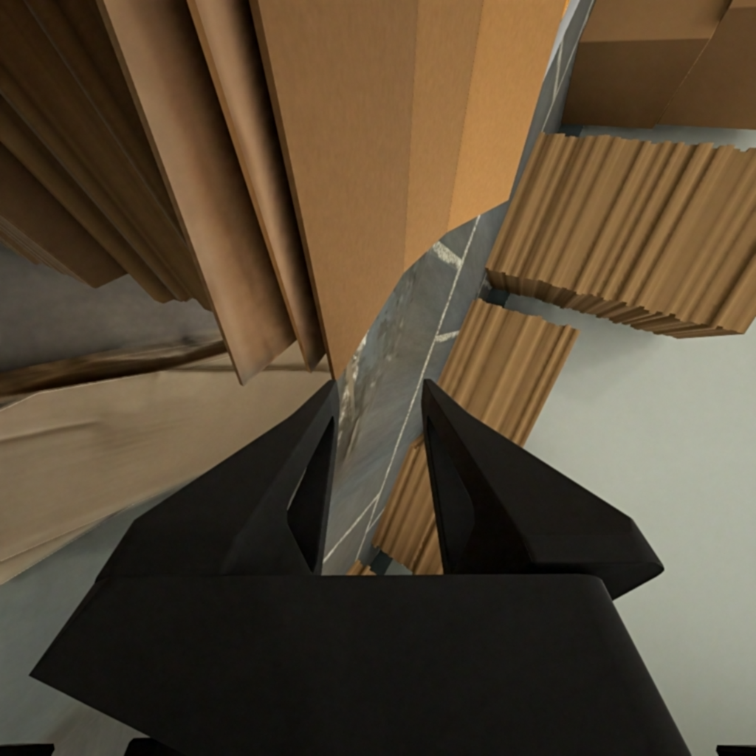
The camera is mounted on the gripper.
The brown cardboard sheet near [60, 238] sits 12.5 cm from the gripper's fingertips.
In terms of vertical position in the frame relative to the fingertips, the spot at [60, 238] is further up.
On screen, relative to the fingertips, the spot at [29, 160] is higher.
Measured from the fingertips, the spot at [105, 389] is 22.1 cm away.
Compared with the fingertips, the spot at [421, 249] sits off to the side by 2.9 cm right.
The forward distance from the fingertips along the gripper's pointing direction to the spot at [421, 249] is 11.6 cm.
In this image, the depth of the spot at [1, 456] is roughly 17.5 cm.
